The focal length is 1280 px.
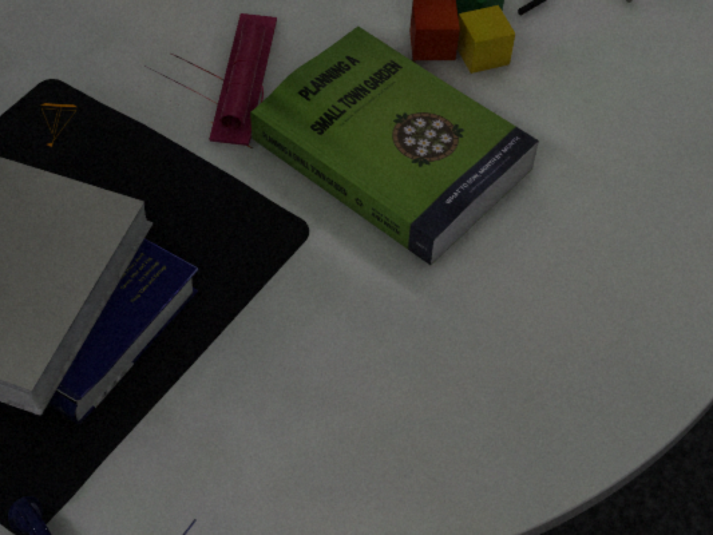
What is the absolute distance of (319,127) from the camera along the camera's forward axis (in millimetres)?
1356

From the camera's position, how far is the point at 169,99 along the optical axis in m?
1.434

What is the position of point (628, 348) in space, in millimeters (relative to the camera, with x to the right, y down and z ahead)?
(267, 80, 1264)

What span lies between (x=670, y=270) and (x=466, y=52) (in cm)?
35.1

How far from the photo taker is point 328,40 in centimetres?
149.8

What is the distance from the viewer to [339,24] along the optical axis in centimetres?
151.5

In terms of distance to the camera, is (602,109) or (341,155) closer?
(341,155)

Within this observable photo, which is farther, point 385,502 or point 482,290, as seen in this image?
point 482,290

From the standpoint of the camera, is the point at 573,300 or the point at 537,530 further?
the point at 573,300

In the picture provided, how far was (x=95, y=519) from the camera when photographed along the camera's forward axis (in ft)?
3.722

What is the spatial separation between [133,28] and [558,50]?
49.9 centimetres

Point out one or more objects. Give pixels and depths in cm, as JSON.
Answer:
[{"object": "green book", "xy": [432, 134], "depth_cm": 135.8}, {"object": "yellow cube", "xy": [490, 50], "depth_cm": 145.4}, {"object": "red cube", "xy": [434, 23], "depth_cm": 145.1}, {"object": "dark pink tube", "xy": [246, 38], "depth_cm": 145.7}, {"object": "blue book", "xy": [170, 285], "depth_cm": 123.6}, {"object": "blue clamp", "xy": [27, 510], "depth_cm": 110.1}]

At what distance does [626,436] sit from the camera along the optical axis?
120.6 cm

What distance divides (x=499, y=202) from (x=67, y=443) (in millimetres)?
514

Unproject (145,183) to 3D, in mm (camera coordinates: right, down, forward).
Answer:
(-224, -89, 1358)

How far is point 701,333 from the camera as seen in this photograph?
127.8cm

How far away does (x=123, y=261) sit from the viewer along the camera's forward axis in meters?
1.244

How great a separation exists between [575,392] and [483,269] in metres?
0.164
